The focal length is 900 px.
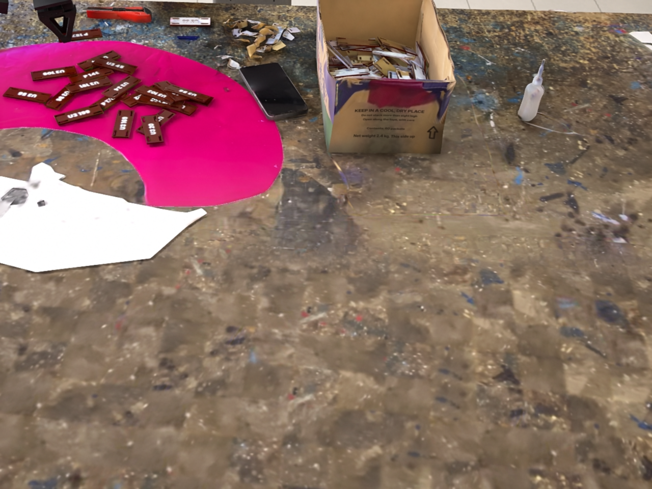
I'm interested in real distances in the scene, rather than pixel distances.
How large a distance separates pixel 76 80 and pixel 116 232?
426 mm

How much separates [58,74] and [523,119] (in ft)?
2.806

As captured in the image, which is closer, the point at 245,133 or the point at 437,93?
the point at 437,93

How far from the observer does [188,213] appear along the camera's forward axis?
4.594 feet

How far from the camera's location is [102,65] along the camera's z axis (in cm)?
168.2

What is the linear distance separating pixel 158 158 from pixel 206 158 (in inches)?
3.12

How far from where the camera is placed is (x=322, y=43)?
156.8 cm

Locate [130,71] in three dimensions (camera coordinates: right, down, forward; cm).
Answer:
(-36.4, -32.2, 167.8)

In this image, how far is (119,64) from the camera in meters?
1.691

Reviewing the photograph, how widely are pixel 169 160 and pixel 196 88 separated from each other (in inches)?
8.59

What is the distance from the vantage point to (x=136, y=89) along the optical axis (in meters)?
1.629

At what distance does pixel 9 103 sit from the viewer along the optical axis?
5.214ft

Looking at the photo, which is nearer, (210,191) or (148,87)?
(210,191)

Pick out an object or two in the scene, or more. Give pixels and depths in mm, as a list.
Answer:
- black smartphone [285,104]: 1620 mm
- white paper [79,223]: 1369 mm

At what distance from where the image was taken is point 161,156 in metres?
1.504

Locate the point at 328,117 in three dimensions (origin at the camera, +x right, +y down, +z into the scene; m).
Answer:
(0.004, -0.215, 1.527)

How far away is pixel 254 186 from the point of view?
4.792 ft

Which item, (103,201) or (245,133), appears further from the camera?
(245,133)
